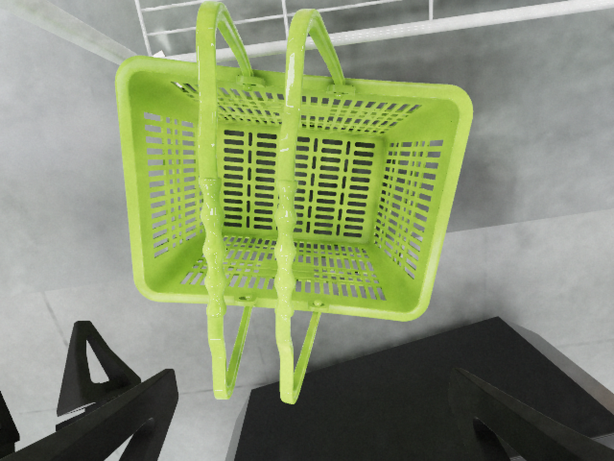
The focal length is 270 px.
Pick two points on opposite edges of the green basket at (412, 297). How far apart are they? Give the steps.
Actual span ≈ 17.3 cm
Edge pixels: (275, 336), (300, 9)
Apparent span = √((300 − 275)² + (336 − 9)²) = 328 px
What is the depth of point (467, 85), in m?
0.420
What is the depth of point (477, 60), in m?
0.410
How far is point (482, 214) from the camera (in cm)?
47.4
